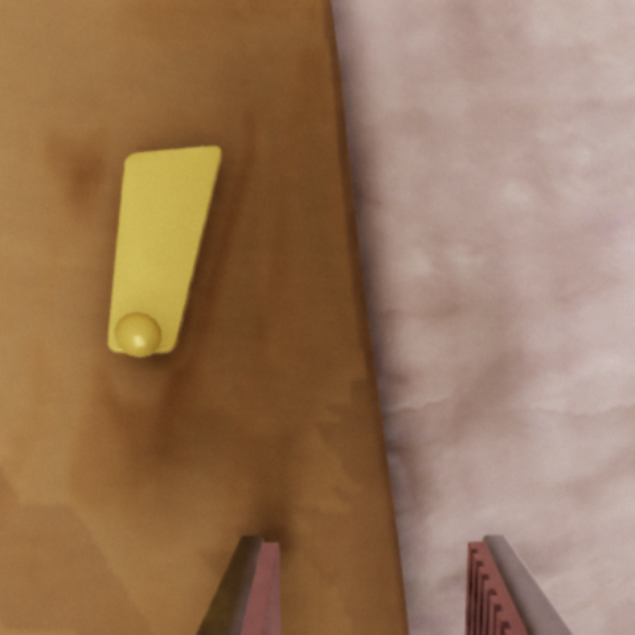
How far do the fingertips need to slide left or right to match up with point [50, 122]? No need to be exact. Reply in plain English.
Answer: Best guess: 7 cm left.
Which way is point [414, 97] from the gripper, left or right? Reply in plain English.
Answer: That's right.
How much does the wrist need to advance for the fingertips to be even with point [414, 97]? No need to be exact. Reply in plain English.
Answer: 5 cm ahead.
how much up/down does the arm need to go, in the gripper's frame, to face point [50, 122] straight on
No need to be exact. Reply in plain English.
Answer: 9 cm up.
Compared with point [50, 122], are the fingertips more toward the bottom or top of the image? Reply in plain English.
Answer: The fingertips are nearer the bottom of the image than point [50, 122].
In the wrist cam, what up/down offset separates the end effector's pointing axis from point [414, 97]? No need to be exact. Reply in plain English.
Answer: It's 10 cm up.
